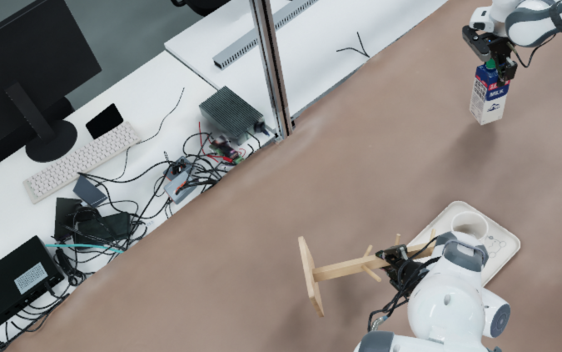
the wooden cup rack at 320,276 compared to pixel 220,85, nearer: the wooden cup rack at 320,276
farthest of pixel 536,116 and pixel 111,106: pixel 111,106
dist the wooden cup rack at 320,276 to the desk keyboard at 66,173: 3.5 ft
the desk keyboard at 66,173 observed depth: 6.5 ft
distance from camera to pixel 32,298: 5.6 ft
